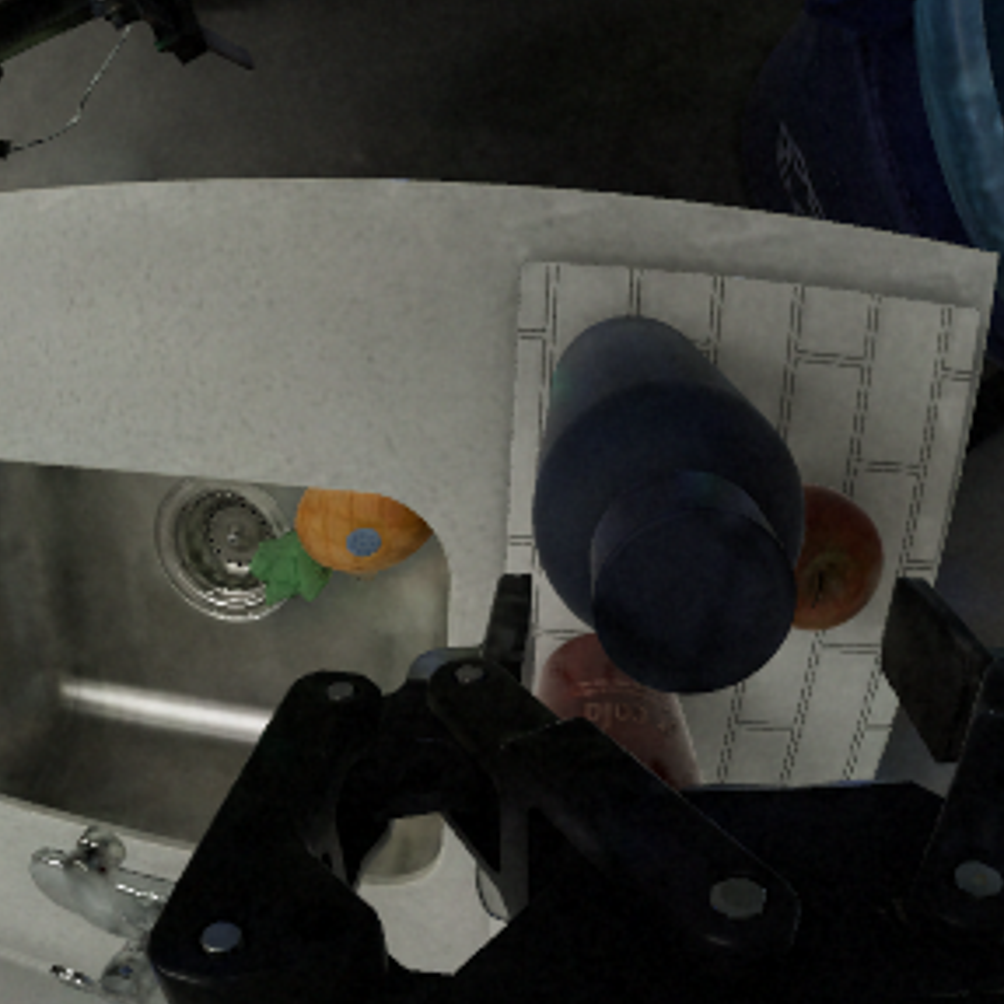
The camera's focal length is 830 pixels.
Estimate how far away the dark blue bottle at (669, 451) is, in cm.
20.4
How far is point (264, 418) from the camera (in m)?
0.388
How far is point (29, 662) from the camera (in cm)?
60.8
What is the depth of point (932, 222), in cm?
48.6
